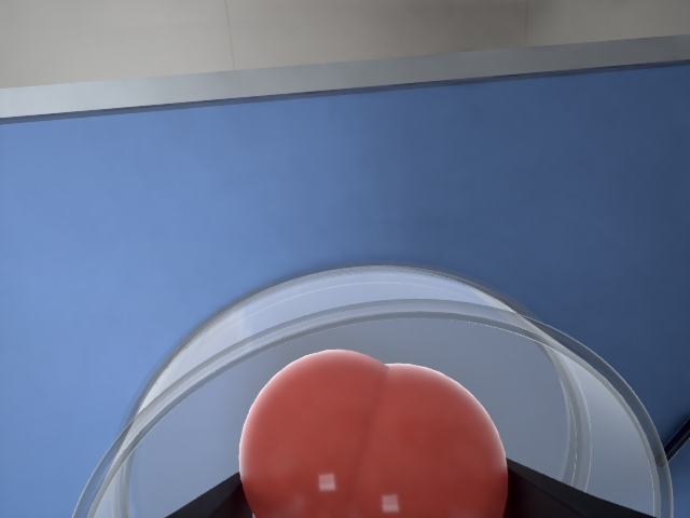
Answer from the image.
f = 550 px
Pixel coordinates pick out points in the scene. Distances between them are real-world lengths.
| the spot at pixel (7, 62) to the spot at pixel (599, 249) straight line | 87 cm |
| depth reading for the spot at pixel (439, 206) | 13 cm |
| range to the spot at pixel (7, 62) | 77 cm |
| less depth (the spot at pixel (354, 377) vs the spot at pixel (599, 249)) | the spot at pixel (354, 377) |
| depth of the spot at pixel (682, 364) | 15 cm |
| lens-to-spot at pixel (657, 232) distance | 14 cm |
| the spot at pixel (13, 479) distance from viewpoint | 13 cm |
